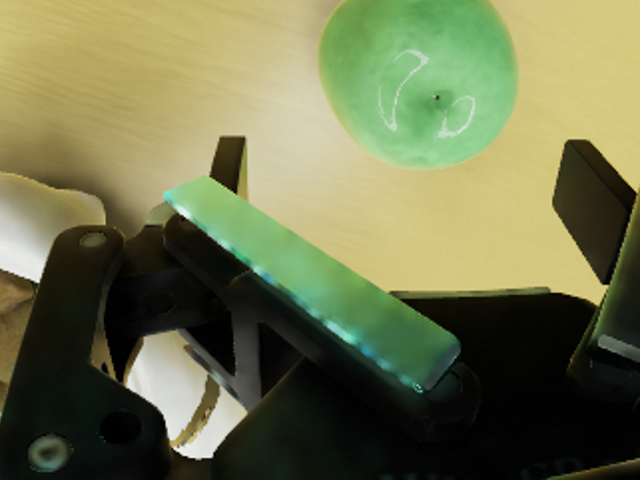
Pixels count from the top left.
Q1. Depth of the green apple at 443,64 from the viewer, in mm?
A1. 204mm.

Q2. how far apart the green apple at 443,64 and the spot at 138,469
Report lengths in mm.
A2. 172mm.

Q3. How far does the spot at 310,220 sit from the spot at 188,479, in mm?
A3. 256mm.

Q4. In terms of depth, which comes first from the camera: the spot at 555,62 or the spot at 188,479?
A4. The spot at 188,479.

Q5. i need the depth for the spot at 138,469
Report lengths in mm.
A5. 72mm.

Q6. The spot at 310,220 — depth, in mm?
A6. 330mm.

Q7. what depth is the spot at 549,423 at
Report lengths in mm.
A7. 79mm.

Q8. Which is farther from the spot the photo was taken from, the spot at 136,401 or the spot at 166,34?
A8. The spot at 166,34.

